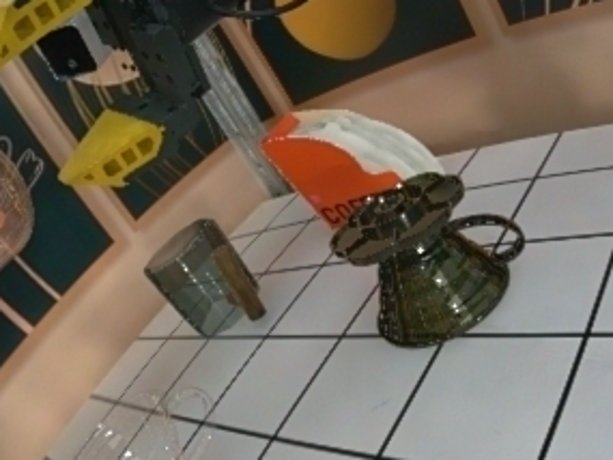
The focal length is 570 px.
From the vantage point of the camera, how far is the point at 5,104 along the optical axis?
0.666m

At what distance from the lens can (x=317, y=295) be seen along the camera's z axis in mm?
521

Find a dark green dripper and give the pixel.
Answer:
[431,295]

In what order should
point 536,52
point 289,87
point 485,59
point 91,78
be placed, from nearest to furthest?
point 536,52
point 485,59
point 91,78
point 289,87

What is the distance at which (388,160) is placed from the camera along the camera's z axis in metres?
0.548

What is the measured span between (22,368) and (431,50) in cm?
61.9

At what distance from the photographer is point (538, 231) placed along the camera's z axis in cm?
40.4

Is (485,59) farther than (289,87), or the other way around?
(289,87)

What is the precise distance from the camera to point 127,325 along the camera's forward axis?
74.2 cm

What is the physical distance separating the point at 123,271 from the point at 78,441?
240 mm

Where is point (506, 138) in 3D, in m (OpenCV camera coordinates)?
(0.239, -0.118, 0.663)

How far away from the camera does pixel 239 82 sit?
0.867 meters

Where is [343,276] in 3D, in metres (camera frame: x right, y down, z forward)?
(0.034, 0.043, 0.523)

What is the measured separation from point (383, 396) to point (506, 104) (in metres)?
0.428

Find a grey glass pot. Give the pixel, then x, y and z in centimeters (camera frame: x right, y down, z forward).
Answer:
(211, 308), at (-9.6, 7.5, 56.3)

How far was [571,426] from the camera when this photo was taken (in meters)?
0.243

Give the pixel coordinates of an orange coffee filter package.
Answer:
(306, 173)

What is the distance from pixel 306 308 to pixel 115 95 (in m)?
0.464

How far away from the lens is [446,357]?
343mm
